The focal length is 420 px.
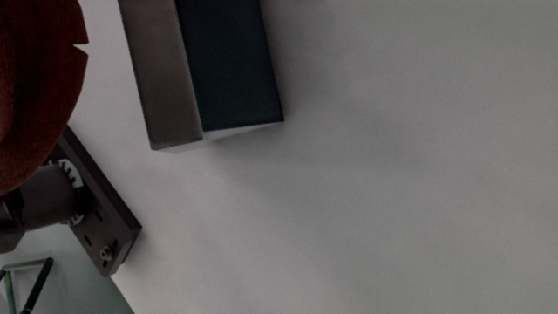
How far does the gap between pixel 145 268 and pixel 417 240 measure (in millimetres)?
295

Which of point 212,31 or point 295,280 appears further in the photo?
point 295,280

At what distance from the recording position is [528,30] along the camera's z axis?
0.706ft

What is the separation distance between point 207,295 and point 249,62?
8.84 inches

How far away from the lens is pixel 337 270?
303mm

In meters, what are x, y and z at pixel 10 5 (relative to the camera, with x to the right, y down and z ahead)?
(-0.064, -0.036, 0.101)

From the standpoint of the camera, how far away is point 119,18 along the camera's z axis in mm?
406

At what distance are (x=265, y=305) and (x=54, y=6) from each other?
296 millimetres

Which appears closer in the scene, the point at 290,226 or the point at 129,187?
the point at 290,226

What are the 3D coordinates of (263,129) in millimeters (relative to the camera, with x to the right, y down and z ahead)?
(-12, -21, 324)

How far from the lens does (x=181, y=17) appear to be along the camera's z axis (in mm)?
240

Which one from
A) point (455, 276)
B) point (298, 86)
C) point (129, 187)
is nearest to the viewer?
point (455, 276)

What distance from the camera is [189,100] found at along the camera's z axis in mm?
228

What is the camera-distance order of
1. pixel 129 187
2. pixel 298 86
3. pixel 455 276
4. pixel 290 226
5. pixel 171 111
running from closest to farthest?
pixel 171 111 < pixel 455 276 < pixel 298 86 < pixel 290 226 < pixel 129 187

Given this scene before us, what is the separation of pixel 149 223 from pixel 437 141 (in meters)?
0.296

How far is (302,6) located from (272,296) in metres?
0.226

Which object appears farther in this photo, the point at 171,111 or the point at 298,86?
the point at 298,86

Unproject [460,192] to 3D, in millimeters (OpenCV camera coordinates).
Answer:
(107, 21, 246)

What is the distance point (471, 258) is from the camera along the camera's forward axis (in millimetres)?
248

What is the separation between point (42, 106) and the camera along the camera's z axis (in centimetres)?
10.9

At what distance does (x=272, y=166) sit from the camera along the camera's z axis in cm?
32.4

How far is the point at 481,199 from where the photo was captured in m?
0.240

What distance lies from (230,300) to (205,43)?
0.755ft
